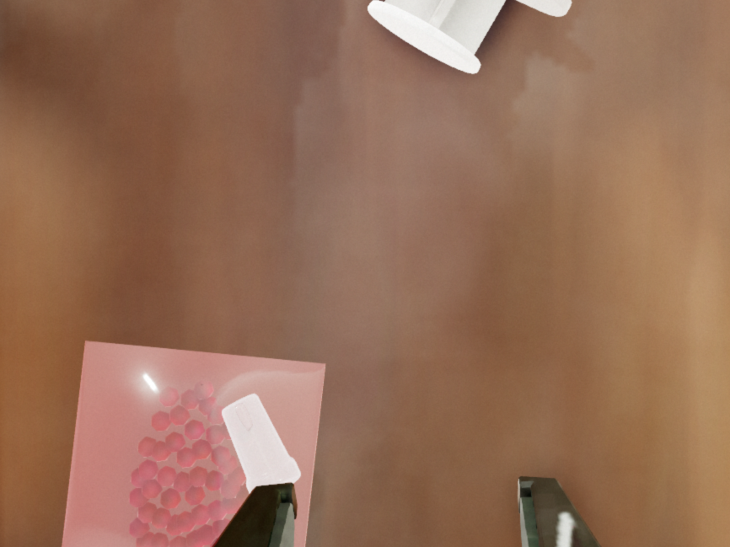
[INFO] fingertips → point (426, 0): 7.1 cm
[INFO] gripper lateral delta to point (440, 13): 0.4 cm right
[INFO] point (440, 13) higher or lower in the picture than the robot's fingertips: higher
